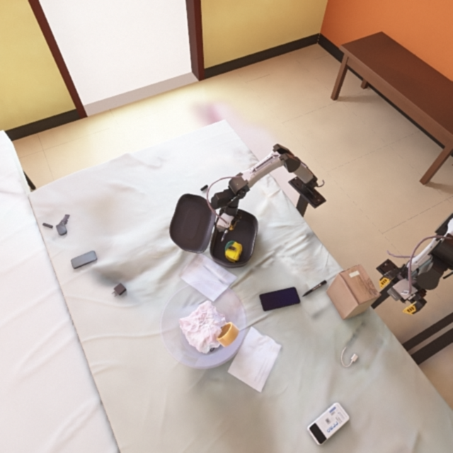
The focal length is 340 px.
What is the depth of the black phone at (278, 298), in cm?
154.4
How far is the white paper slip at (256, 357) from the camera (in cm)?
131.4
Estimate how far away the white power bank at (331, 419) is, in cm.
122.2
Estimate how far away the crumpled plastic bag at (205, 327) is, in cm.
136.0
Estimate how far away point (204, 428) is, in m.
1.237
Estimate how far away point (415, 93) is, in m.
2.311
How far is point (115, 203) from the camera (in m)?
1.767
